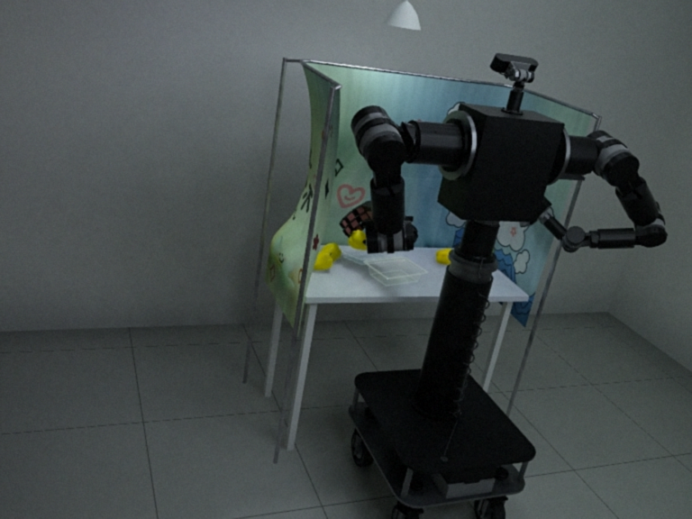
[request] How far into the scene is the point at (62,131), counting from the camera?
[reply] Approximately 3.00 m
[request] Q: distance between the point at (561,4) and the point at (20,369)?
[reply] Approximately 3.25 m
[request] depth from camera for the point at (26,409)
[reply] Approximately 2.80 m
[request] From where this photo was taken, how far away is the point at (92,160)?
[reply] Approximately 3.10 m
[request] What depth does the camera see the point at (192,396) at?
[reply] Approximately 3.06 m
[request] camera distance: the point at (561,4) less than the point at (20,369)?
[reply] No
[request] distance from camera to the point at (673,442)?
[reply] Approximately 3.36 m
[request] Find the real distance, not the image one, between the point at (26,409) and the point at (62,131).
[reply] Approximately 1.21 m
